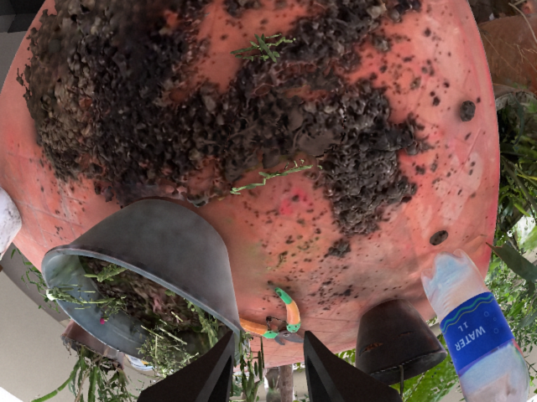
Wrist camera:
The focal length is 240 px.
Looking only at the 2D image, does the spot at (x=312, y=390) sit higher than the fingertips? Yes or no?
No
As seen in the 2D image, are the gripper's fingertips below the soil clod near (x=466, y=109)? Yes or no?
Yes
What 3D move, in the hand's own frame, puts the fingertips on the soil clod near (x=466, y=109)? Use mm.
187 mm to the right, 157 mm up and 71 mm forward
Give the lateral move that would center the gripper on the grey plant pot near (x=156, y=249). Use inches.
3.2 in to the left
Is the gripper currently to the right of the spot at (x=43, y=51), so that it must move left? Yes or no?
Yes
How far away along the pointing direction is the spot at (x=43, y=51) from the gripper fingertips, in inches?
Roughly 2.4 in
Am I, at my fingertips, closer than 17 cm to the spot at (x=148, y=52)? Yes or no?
No
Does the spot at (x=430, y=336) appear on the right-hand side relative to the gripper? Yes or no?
Yes
